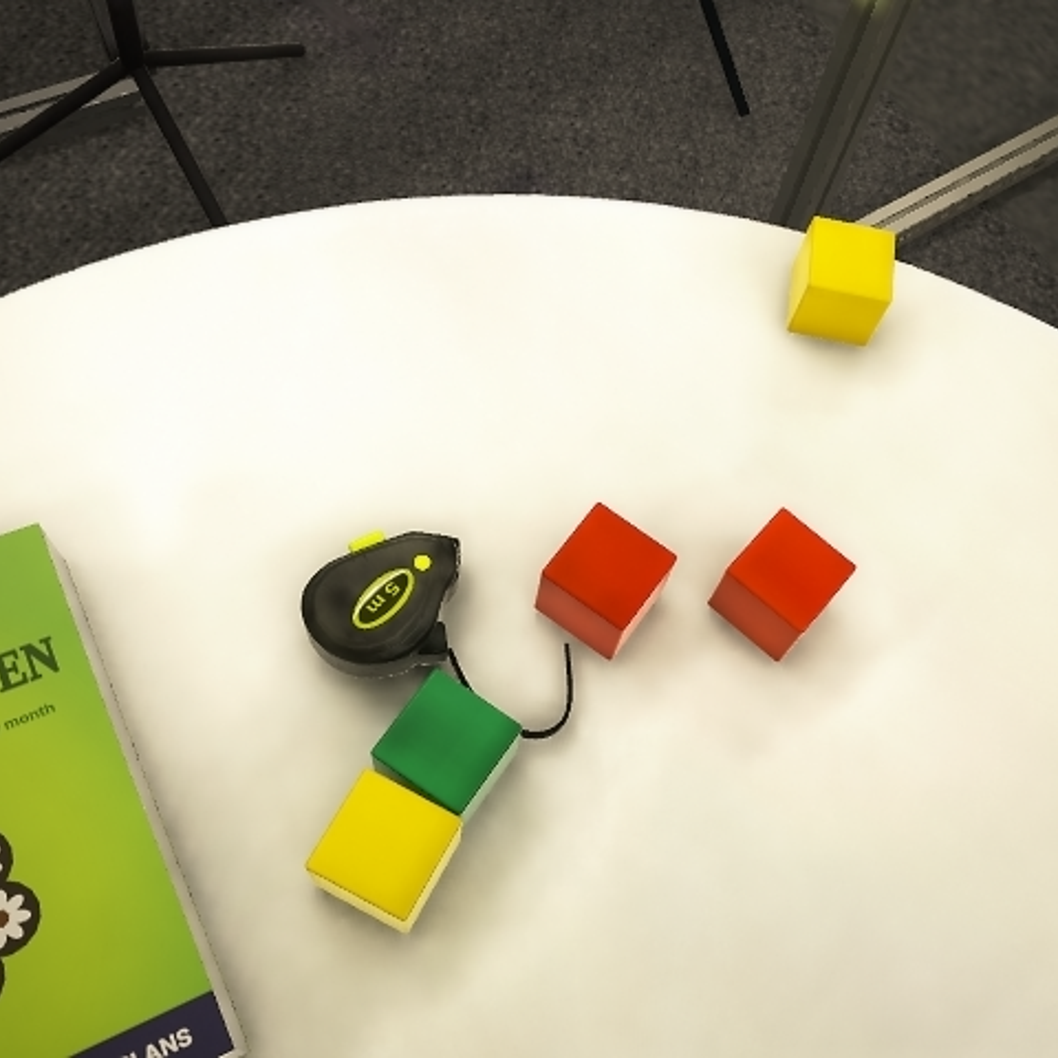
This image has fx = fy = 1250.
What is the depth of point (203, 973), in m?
0.517
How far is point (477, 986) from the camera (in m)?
0.575
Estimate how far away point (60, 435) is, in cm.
65.0
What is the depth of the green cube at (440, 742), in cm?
59.3
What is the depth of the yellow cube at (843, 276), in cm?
72.2
